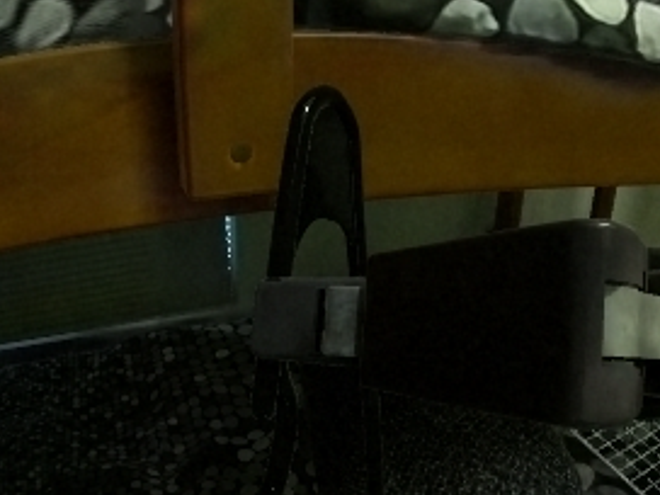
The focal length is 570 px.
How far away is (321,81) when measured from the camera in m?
0.279

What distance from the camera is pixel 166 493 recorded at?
2.867 ft

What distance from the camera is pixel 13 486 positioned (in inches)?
33.97

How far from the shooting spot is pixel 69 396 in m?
1.153

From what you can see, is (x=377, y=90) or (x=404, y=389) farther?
(x=377, y=90)

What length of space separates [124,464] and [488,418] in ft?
2.157

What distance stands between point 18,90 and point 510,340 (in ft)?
0.779

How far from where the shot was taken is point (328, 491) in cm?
82.1

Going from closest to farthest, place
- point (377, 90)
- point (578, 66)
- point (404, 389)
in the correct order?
point (404, 389), point (377, 90), point (578, 66)

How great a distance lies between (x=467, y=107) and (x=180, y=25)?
0.551 feet

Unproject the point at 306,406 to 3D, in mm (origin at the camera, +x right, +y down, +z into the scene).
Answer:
(-43, 297, 1036)

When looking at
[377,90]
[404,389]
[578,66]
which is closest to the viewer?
[404,389]

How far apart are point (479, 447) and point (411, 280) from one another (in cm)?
83.4

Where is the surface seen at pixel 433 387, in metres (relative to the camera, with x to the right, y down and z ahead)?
(0.017, 0.022, 0.088)

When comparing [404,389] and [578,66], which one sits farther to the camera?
[578,66]

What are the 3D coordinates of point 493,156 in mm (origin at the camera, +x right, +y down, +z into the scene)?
(99, -56, 334)

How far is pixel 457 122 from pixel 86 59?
199 millimetres

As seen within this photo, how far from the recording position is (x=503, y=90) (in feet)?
1.049

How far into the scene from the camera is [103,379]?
1.213 m

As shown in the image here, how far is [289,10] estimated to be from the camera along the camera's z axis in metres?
0.235

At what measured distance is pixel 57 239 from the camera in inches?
10.06

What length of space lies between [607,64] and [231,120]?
25.8 centimetres
